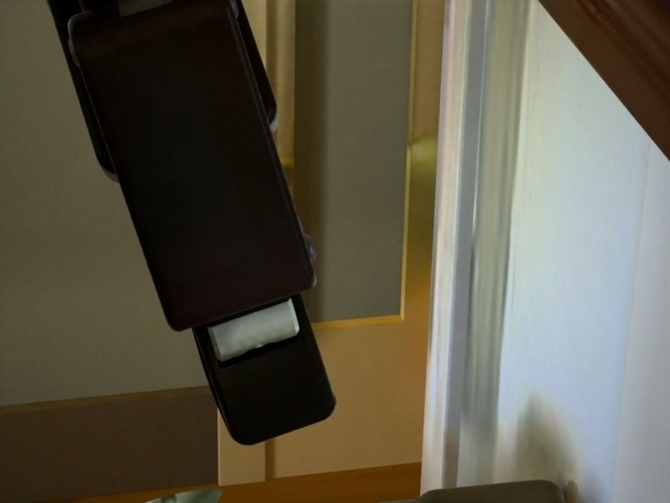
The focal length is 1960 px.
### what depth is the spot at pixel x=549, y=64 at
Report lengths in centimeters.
~108.4 centimetres

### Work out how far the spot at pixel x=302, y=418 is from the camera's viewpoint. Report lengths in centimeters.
~38.7 centimetres

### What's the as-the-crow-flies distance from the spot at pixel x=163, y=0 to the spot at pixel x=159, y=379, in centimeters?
~193.4 centimetres

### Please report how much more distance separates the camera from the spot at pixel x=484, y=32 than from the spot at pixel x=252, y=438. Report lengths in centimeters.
~81.7 centimetres

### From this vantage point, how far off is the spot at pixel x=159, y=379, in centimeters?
~223.9 centimetres

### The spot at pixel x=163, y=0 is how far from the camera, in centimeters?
~32.2 centimetres

